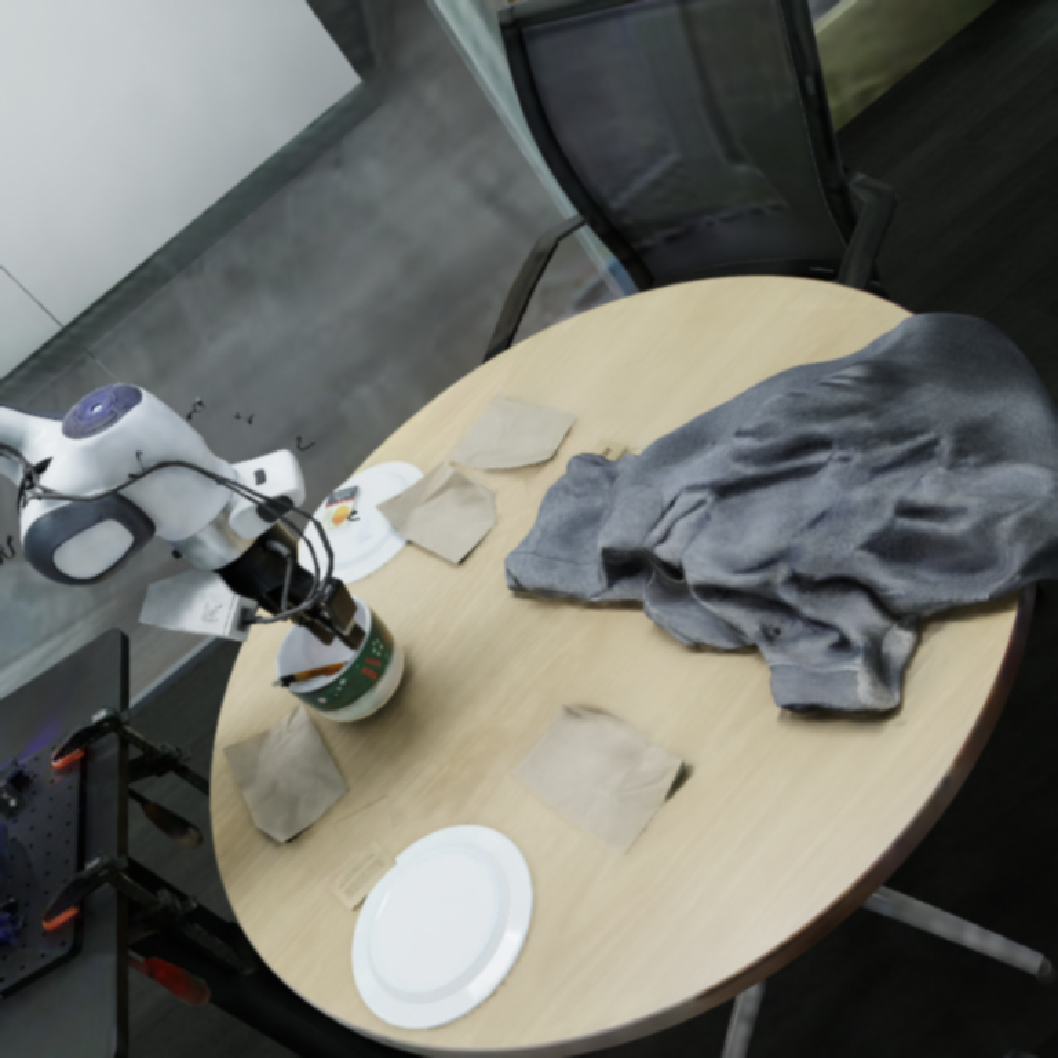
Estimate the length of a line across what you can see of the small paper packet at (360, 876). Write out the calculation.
Actual size ≈ 6.1 cm
Opposite edges: (339, 899), (385, 852)
Size in the image = sqrt((385 - 339)^2 + (899 - 852)^2) = 66 px
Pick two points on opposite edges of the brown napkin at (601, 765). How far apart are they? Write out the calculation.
Actual size ≈ 10.1 cm
Opposite edges: (567, 818), (629, 724)
Size in the image = sqrt((629 - 567)^2 + (818 - 724)^2) = 113 px
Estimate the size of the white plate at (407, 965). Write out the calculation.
Actual size ≈ 18.9 cm
Opposite edges: (375, 1015), (510, 840)
Size in the image = sqrt((510 - 375)^2 + (1015 - 840)^2) = 221 px
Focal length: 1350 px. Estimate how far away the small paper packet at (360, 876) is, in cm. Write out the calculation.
Depth = focal length * actual size / size in the image = 1350 * 6.1 / 66 = 124.8 cm
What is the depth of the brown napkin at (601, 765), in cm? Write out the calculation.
Depth = focal length * actual size / size in the image = 1350 * 10.1 / 113 = 120.7 cm
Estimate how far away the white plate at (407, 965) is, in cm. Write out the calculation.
Depth = focal length * actual size / size in the image = 1350 * 18.9 / 221 = 115.5 cm
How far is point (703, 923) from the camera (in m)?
1.07
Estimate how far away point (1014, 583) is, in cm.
109.4
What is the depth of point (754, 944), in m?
1.04
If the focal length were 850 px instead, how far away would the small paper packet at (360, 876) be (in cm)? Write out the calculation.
Depth = focal length * actual size / size in the image = 850 * 6.1 / 66 = 78.6 cm
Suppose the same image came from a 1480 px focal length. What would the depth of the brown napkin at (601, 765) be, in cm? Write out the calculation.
Depth = focal length * actual size / size in the image = 1480 * 10.1 / 113 = 132.3 cm
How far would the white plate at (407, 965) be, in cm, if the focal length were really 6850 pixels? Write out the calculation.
Depth = focal length * actual size / size in the image = 6850 * 18.9 / 221 = 585.8 cm
